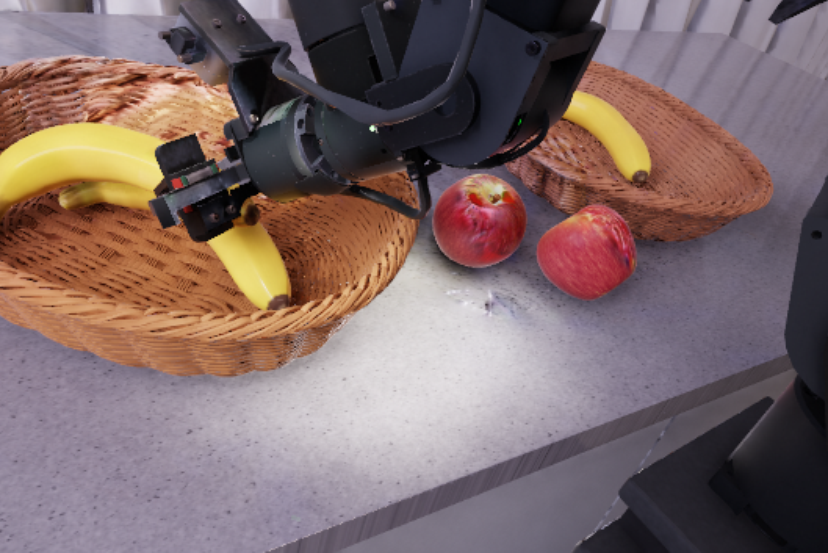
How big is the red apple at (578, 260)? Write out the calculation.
Real span ≈ 7.4 cm
Endpoints: (549, 280), (629, 227)
Span in the image = √((629 − 549)² + (280 − 227)²) = 96 px
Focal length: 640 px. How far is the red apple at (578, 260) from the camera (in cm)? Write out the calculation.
Distance = focal length × real span ÷ span in the image = 640 × 7.4 ÷ 96 = 49.3 cm
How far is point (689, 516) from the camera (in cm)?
26.1
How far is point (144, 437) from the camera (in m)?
0.351
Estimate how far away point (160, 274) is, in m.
0.451
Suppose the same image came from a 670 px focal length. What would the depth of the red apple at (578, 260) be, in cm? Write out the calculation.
Distance = focal length × real span ÷ span in the image = 670 × 7.4 ÷ 96 = 51.6 cm
